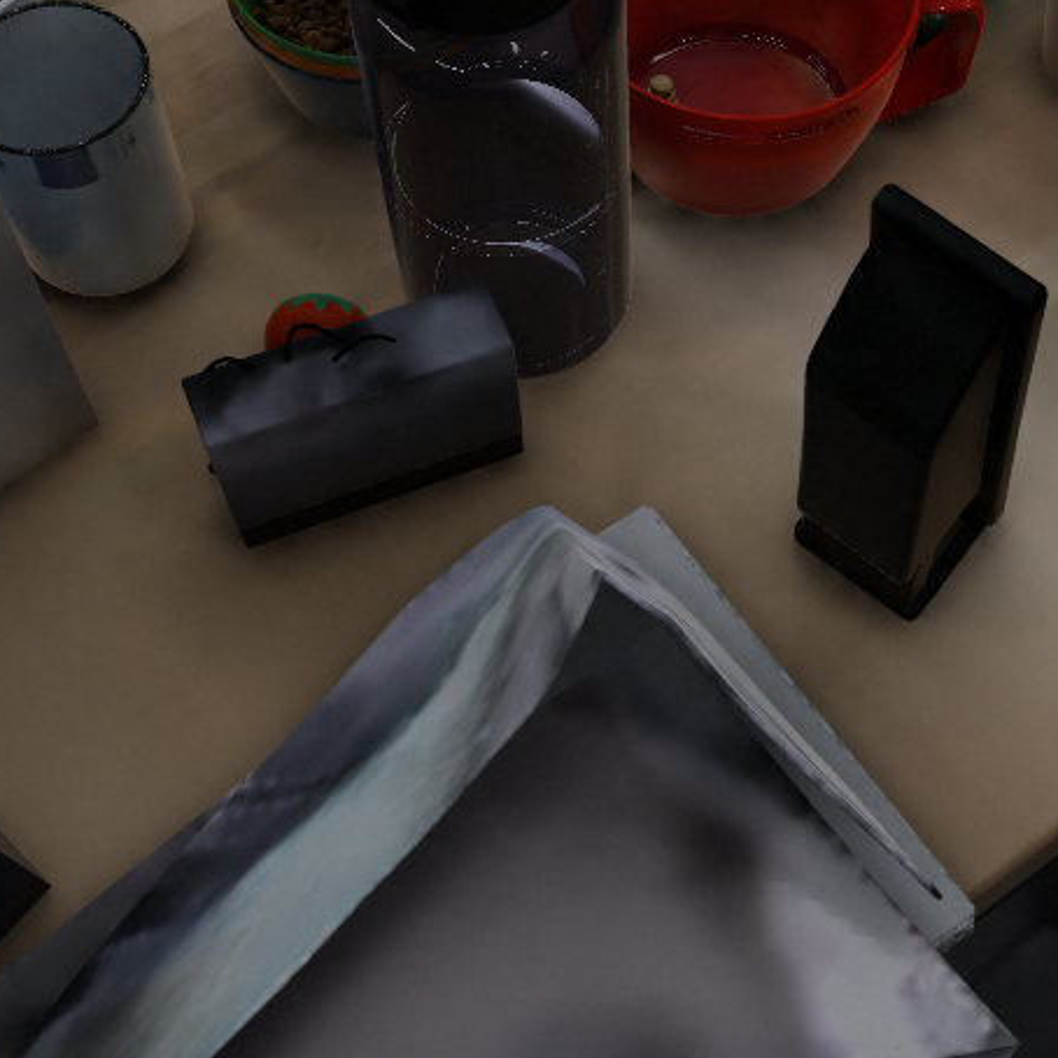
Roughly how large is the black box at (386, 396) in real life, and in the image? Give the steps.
True span ≈ 11.3 cm
Edge pixels: (210, 458), (514, 352)
Apparent span = √((514 − 210)² + (458 − 352)²) = 322 px
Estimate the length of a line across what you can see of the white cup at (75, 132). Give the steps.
True span ≈ 11.1 cm
Edge pixels: (14, 9), (150, 281)
Apparent span = √((150 − 14)² + (281 − 9)²) = 304 px
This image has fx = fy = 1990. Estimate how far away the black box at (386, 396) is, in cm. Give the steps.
Distance from the camera = focal length × true span ÷ apparent span = 1990 × 11.3 ÷ 322 = 69.8 cm
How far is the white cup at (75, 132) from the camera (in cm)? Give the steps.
Distance from the camera = focal length × true span ÷ apparent span = 1990 × 11.1 ÷ 304 = 72.7 cm
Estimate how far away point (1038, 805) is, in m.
0.71
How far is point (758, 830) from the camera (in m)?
0.67
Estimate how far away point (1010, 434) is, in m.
0.68
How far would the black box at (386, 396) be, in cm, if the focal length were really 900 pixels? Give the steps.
Distance from the camera = focal length × true span ÷ apparent span = 900 × 11.3 ÷ 322 = 31.6 cm
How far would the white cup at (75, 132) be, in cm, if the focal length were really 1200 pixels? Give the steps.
Distance from the camera = focal length × true span ÷ apparent span = 1200 × 11.1 ÷ 304 = 43.8 cm
